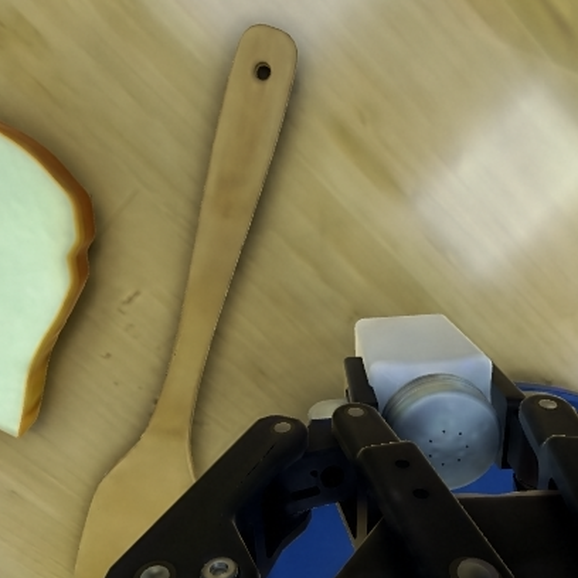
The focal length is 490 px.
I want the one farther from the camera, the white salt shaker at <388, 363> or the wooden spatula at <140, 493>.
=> the wooden spatula
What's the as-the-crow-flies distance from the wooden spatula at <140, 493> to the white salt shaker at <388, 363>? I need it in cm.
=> Best guess: 18.3 cm.
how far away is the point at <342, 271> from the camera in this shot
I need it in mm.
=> I'd say 229 mm.
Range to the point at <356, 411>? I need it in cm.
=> Roughly 11.9 cm from the viewpoint.
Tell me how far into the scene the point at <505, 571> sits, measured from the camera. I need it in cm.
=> 6.5 cm or so.
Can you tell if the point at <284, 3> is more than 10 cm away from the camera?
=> yes
